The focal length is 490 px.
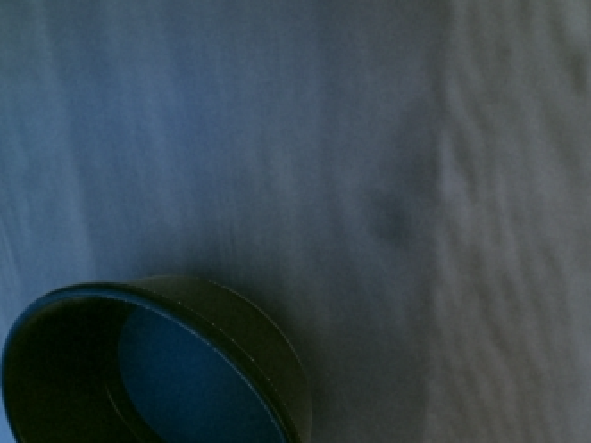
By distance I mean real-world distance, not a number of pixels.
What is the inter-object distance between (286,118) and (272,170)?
19 mm

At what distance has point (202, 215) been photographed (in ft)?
0.63

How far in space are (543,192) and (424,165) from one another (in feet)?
0.12

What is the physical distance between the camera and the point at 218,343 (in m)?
0.15

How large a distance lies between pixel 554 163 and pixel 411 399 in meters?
0.10

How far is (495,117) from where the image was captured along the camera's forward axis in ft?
0.46

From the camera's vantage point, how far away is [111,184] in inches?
8.07

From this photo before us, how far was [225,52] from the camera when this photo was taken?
167 millimetres

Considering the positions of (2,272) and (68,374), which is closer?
(68,374)

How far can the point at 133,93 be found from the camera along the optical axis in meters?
0.19

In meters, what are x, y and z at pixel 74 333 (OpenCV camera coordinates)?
(-0.089, 0.045, 0.207)

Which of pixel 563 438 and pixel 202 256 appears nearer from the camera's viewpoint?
pixel 563 438

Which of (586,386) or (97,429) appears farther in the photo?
(97,429)

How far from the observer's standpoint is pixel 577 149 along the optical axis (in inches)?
5.22

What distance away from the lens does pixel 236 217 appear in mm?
186

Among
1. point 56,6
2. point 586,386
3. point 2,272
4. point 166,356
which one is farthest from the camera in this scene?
point 2,272

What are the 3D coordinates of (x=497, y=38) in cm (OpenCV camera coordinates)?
(5.7, -5.1, 13.3)

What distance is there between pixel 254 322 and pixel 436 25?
0.11 m

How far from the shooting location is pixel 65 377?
21.5cm

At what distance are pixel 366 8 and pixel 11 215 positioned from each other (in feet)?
0.60

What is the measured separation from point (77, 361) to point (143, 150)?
96mm

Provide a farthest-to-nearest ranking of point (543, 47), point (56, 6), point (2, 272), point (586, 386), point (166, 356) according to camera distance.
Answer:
point (2, 272) → point (166, 356) → point (56, 6) → point (586, 386) → point (543, 47)

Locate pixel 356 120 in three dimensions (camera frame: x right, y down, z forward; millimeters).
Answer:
(20, -32, 156)
